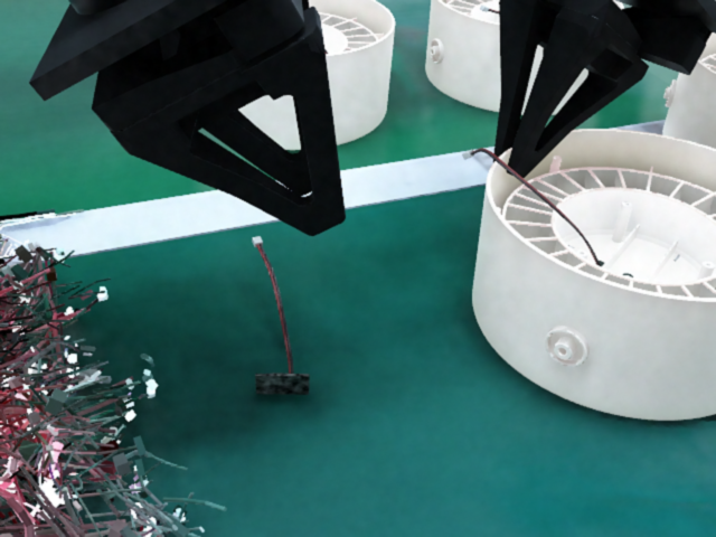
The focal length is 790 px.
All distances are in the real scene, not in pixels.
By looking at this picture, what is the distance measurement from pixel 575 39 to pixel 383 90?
21.2 cm

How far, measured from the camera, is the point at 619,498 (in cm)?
29.2

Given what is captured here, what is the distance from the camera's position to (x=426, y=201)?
0.458 metres

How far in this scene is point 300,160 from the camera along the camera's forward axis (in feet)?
0.962

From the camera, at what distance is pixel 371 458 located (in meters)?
0.303

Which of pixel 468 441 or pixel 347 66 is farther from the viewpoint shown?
pixel 347 66

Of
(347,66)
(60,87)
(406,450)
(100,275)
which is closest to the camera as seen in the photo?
(60,87)

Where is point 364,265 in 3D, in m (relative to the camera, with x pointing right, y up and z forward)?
(0.003, 0.001, 0.405)

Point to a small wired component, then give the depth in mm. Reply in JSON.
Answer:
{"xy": [281, 380], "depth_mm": 323}

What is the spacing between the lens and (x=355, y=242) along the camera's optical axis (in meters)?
0.421

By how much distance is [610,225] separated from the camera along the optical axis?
15.48 inches

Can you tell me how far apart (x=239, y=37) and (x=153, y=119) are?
0.035 metres

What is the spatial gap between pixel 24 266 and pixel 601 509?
282 mm

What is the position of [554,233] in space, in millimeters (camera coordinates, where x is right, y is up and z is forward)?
(87, 16, 348)

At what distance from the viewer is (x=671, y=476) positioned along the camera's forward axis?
30.2 cm

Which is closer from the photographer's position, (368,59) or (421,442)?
(421,442)

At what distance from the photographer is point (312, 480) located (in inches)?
11.53

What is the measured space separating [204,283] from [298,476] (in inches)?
5.01
